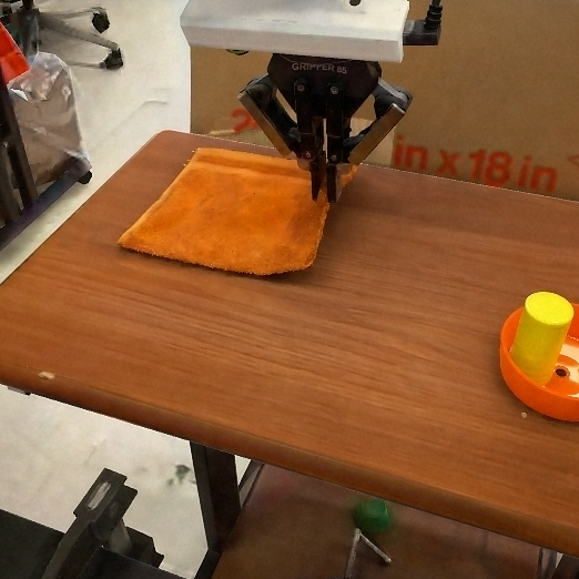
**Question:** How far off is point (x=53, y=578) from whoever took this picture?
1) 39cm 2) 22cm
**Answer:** 1) 39cm

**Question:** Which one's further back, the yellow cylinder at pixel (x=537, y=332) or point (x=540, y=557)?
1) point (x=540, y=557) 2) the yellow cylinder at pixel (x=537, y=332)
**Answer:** 1) point (x=540, y=557)

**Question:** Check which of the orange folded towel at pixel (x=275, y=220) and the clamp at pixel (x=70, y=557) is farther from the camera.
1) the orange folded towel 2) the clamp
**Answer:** 1) the orange folded towel

